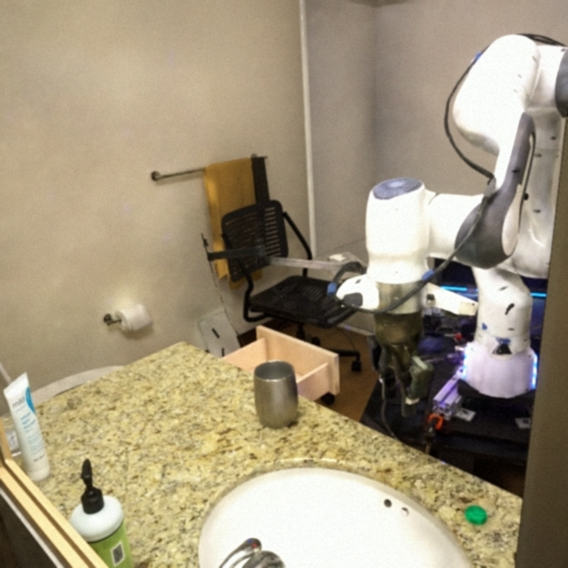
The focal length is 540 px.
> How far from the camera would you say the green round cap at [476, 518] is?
799 millimeters.
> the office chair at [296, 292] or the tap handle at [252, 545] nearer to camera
The tap handle.
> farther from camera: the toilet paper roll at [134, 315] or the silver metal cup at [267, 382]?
The toilet paper roll.
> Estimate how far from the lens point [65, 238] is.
2300 millimeters.
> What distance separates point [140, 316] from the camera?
2517 millimeters.
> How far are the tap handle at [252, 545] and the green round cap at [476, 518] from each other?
363 millimeters.
